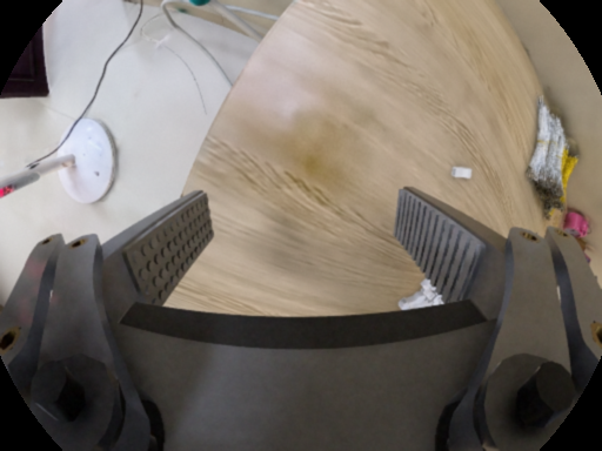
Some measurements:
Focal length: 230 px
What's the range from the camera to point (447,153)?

18.8 cm

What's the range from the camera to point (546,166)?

20.3 cm

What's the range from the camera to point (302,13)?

11.8 cm

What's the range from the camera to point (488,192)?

22.1 cm

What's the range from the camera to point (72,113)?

56.2 cm

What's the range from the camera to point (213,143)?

14.9 cm

